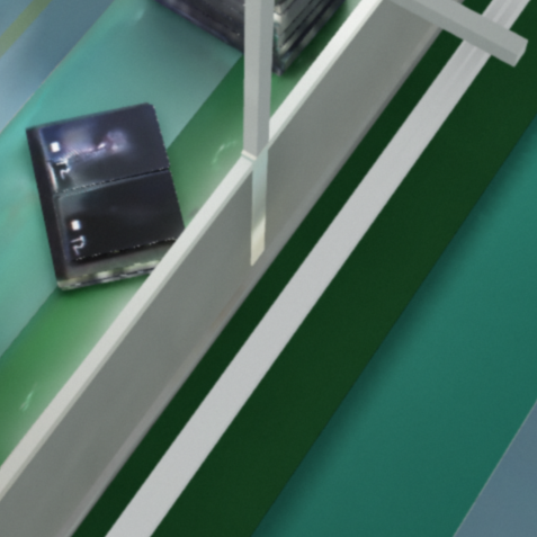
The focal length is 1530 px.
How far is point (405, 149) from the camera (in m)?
2.04
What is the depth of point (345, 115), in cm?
319.4
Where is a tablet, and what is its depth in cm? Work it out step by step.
Position in the image: (141, 204)
Edge pixels: (59, 228), (178, 202)
Size in the image = sqrt((178 - 59)**2 + (228 - 202)**2) = 122 px
Physical size ~ 25.5 cm
Distance = focal length * physical size / size in the image = 1530 * 25.5 / 122 = 319.8 cm
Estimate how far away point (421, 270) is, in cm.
323.6
